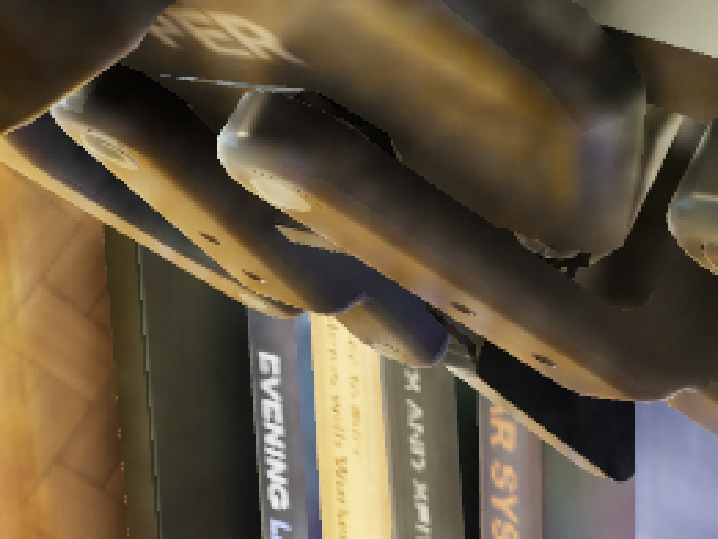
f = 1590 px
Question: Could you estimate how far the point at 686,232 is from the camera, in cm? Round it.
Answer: Depth: 10 cm.

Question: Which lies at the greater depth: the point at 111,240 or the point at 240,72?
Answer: The point at 111,240 is the farther one.

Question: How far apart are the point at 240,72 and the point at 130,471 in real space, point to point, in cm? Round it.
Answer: Around 31 cm, point to point.

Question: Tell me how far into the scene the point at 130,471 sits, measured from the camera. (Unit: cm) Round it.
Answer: Roughly 42 cm from the viewpoint.

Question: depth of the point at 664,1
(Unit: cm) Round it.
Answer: Its depth is about 10 cm.

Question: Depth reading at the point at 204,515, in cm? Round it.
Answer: It's about 43 cm away.

